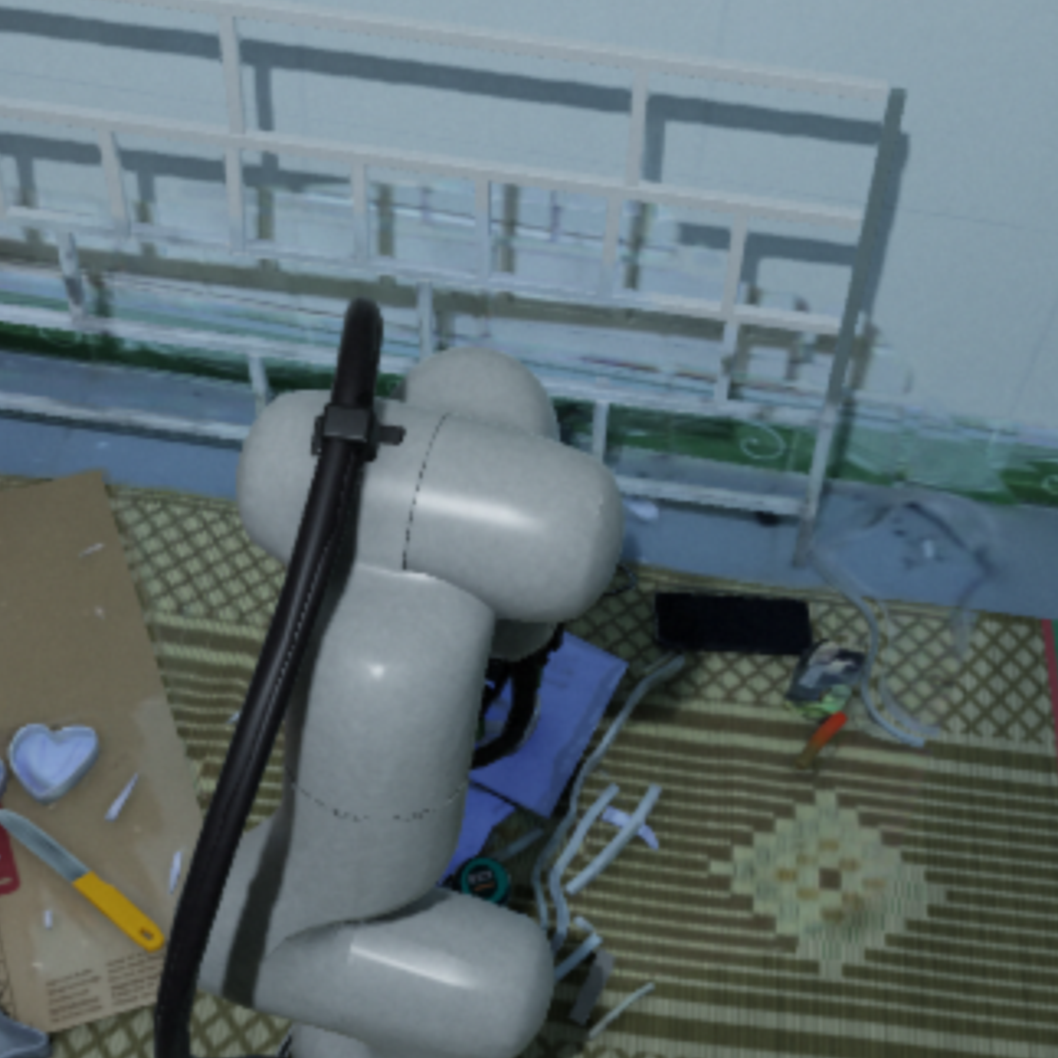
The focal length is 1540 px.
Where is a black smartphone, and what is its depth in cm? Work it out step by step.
Position in the image: (761, 617)
Opposite edges: (655, 619), (812, 629)
Size in pixels = √((812 - 655)² + (629 - 619)²) = 157 px
Real size ≈ 17.4 cm
Depth = focal length · real size / size in pixels = 1540 · 17.4 / 157 = 170.7 cm
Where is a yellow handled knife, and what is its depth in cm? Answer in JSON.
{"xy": [126, 912], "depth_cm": 139.7}
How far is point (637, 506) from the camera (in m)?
1.789
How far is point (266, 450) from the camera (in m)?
0.847
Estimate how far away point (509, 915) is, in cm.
102.3
